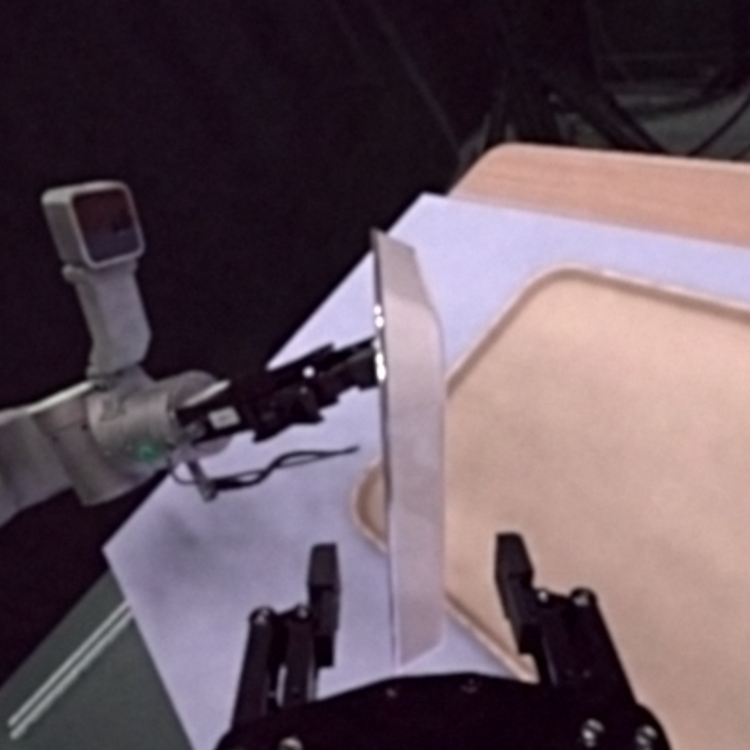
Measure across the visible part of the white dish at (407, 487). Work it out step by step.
Real size: about 15.5 cm
Edges: (405, 243), (425, 655)
Size in pixels = sqrt((425 - 405)^2 + (655 - 243)^2) = 412 px
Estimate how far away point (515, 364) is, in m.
0.45
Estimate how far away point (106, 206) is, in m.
0.34
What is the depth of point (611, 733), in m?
0.12
